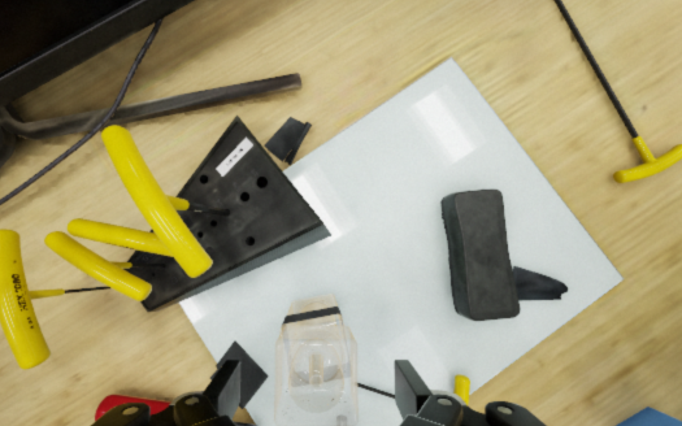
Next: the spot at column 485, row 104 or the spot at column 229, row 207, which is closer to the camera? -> The spot at column 229, row 207
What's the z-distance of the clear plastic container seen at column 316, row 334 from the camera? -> 18.0 cm
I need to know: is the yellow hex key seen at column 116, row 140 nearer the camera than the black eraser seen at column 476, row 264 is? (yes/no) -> Yes
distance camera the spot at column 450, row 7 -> 36.4 cm
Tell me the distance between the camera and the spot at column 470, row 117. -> 34.9 cm
